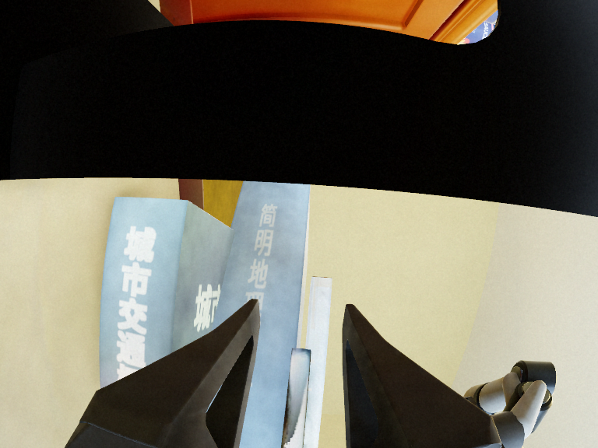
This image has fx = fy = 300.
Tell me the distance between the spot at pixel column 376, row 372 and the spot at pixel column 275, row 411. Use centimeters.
7.5 centimeters
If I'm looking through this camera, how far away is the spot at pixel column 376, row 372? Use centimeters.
6.1 centimeters
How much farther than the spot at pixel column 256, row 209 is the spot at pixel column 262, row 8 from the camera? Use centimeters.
17.3 centimeters
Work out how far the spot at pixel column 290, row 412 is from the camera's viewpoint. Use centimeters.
10.3 centimeters
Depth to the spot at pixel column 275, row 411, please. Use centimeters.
11.2 centimeters
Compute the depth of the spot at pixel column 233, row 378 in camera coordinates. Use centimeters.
9.3 centimeters
